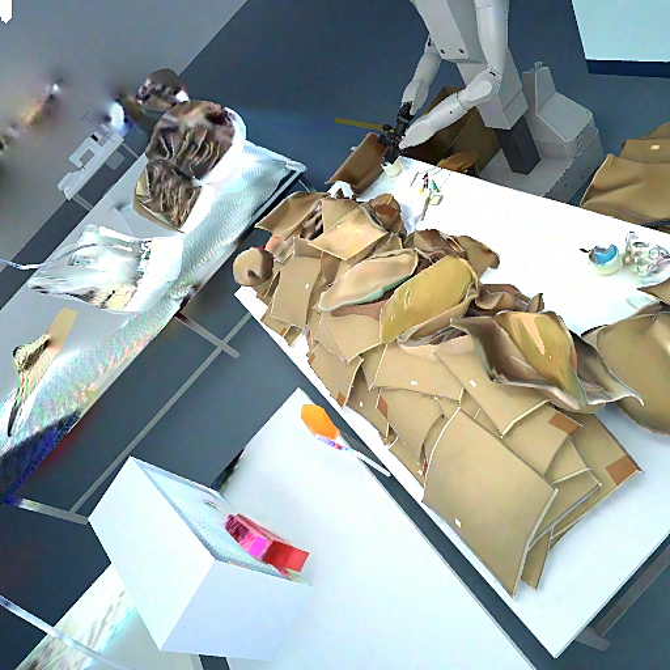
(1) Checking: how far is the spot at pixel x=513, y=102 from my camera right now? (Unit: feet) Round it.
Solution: 8
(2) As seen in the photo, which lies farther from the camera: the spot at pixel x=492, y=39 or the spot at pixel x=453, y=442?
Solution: spot at pixel x=492, y=39
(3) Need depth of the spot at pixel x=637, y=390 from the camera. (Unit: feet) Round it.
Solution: 4
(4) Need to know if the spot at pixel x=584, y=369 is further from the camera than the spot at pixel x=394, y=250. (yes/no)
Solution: no
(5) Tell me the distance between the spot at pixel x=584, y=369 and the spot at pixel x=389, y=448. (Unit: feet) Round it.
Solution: 2
